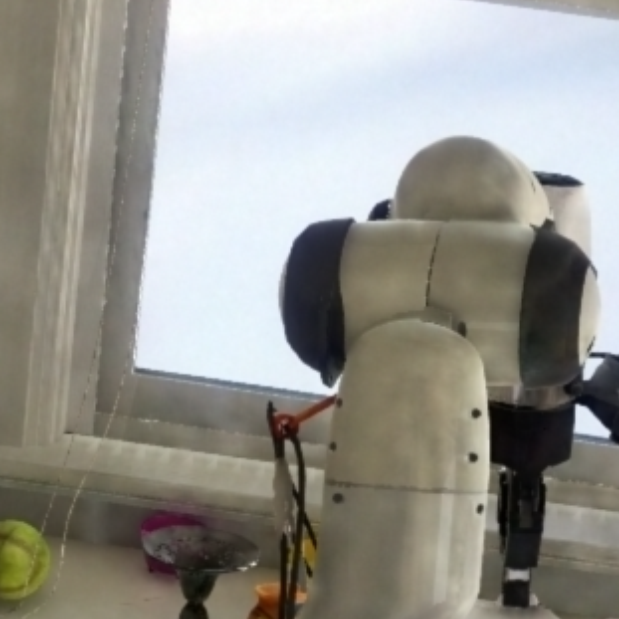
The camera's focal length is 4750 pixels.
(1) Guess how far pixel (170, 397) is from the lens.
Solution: roughly 396 cm
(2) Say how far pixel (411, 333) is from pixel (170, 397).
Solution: roughly 85 cm
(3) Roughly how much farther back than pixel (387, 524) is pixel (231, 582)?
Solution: roughly 79 cm
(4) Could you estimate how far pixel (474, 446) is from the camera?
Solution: roughly 313 cm
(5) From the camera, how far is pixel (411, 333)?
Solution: roughly 313 cm
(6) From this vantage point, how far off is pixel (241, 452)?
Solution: roughly 397 cm
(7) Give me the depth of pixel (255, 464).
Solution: roughly 396 cm
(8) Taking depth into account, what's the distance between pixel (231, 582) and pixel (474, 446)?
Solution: roughly 80 cm
